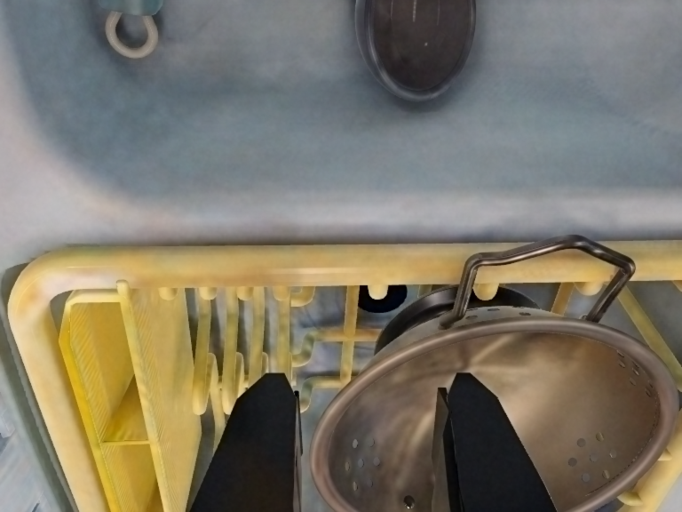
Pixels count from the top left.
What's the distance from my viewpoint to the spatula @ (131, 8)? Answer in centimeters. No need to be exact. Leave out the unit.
14
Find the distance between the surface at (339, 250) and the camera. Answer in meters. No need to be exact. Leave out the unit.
0.13
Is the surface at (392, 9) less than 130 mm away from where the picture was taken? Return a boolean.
false
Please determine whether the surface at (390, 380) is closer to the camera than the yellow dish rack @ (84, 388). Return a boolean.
false
